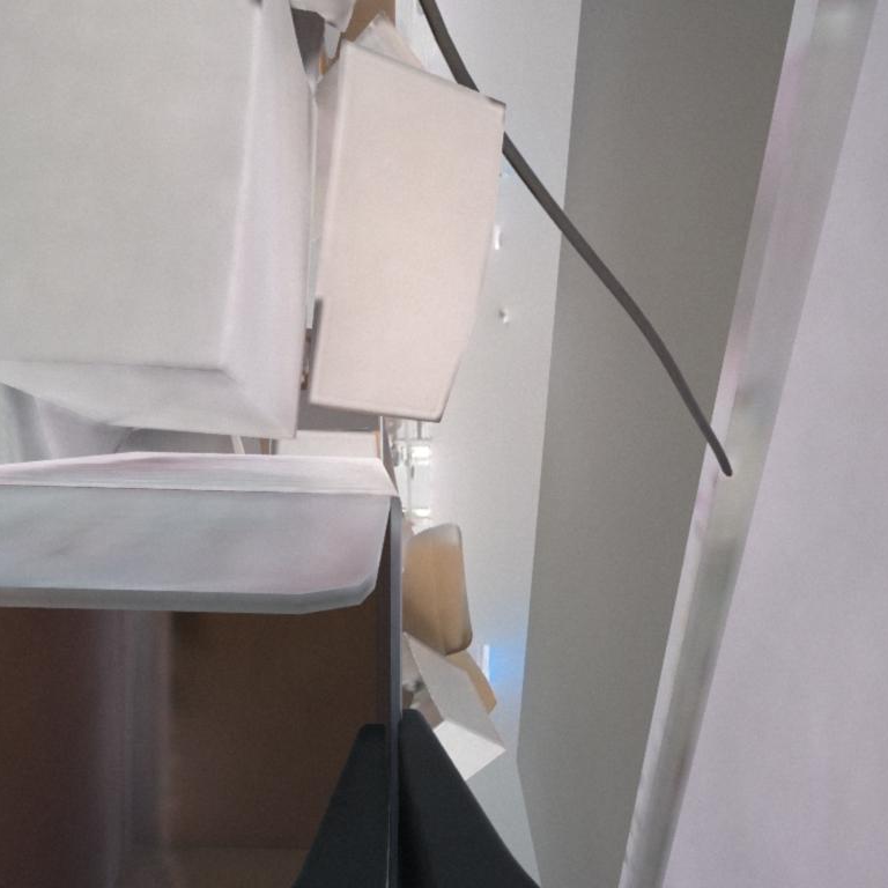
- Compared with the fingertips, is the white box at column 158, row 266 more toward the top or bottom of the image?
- top
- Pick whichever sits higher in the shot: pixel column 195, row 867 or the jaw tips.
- the jaw tips
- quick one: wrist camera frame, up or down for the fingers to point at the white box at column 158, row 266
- up
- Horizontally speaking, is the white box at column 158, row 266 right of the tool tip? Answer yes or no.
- no
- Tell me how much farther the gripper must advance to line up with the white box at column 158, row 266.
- about 9.8 centimeters
